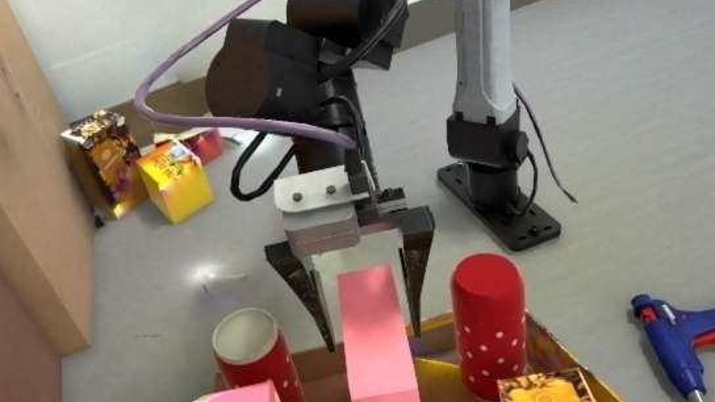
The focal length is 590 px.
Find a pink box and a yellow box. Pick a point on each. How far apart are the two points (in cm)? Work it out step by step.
Pink box: at (377, 375), depth ≈ 39.5 cm
Yellow box: at (183, 185), depth ≈ 91.2 cm
Difference in the image plane ≈ 26.4 cm
Depth difference = 91.2 - 39.5 = 51.7 cm
Straight-line distance = √(difference in the image plane² + depth difference²) = √(26.4² + 51.7²) = 58.1 cm
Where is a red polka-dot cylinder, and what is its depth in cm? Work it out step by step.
Pixel: (476, 296)
Edge pixels: (454, 330), (525, 325)
Apparent size = √((525 - 454)² + (330 - 325)²) = 71 px
Real size ≈ 5.6 cm
Depth = focal length · real size / apparent size = 590 · 5.6 / 71 = 46.5 cm
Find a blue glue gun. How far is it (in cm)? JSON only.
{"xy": [678, 336], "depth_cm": 55.4}
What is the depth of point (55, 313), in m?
0.696
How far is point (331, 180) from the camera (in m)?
0.352
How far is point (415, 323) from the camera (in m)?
0.442
